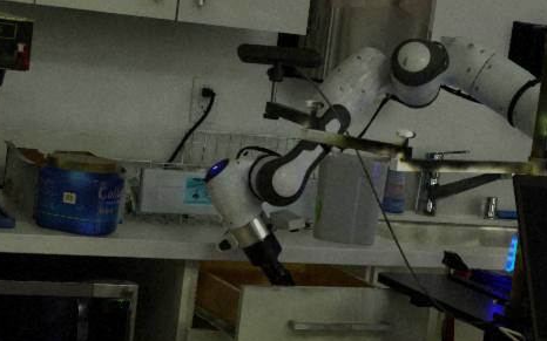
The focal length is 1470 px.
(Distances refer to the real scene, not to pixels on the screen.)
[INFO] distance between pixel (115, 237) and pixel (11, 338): 1.0 feet
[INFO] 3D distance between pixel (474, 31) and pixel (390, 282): 4.2 feet
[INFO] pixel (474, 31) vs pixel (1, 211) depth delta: 3.3 feet
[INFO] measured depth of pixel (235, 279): 11.7 feet
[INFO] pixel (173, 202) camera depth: 11.1 feet
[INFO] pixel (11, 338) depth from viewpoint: 10.3 feet
